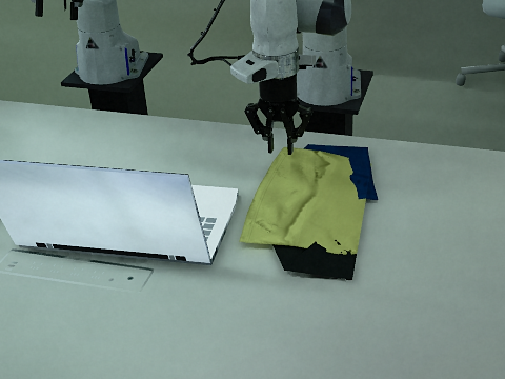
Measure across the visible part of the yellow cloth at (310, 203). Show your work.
Real size ≈ 23.9 cm
Edges: (257, 187), (362, 220)
Size in pixels = √((362 − 257)² + (220 − 187)²) = 110 px
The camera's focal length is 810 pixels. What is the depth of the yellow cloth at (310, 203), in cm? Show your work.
Depth = focal length × real size / size in pixels = 810 × 23.9 / 110 = 176.0 cm
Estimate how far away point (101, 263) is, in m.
1.531
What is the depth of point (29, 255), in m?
1.556
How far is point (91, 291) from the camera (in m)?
1.464
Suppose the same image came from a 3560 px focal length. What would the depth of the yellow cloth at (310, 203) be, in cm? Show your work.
Depth = focal length × real size / size in pixels = 3560 × 23.9 / 110 = 773.5 cm
